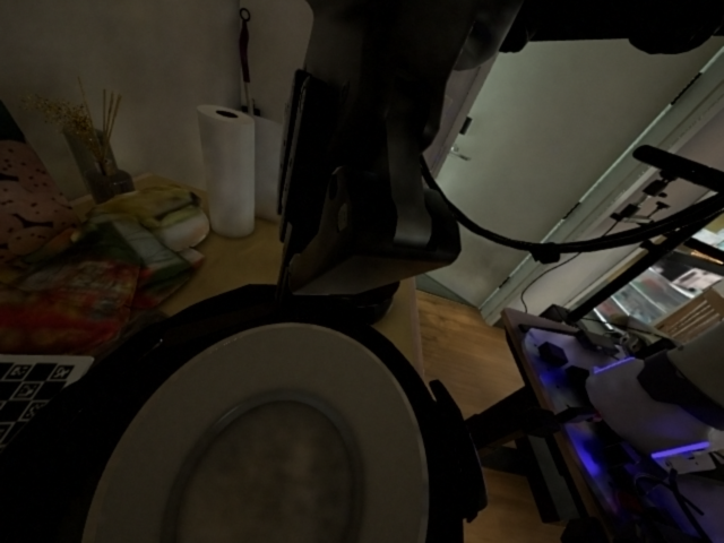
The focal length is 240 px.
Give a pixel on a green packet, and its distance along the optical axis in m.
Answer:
(153, 267), 0.480 m

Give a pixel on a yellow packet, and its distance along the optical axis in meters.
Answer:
[146, 201], 0.562 meters

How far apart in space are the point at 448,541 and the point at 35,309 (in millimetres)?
565

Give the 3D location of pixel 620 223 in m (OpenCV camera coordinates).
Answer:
(1.424, -0.265, 1.338)

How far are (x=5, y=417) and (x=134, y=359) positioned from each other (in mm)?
240

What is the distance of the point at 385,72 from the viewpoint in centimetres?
4.8

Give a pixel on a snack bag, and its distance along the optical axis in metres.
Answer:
[50, 276], 0.374 metres

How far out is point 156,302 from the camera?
17.45 inches

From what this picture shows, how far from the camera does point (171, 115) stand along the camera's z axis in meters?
0.814

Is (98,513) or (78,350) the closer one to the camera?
(98,513)

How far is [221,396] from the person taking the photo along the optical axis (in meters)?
0.262

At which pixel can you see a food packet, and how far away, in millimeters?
(194, 229), 584 millimeters

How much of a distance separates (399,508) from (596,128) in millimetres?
1861

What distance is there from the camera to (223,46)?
950 mm

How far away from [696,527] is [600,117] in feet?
5.418

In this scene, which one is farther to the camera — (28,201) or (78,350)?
(28,201)

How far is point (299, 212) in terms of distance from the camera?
3.43 inches

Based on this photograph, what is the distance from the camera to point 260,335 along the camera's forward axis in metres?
0.235

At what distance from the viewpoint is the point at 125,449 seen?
0.484 feet

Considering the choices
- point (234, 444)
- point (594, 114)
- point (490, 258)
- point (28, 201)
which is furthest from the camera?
point (490, 258)

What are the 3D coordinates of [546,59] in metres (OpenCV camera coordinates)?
(0.963, -1.105, 1.265)
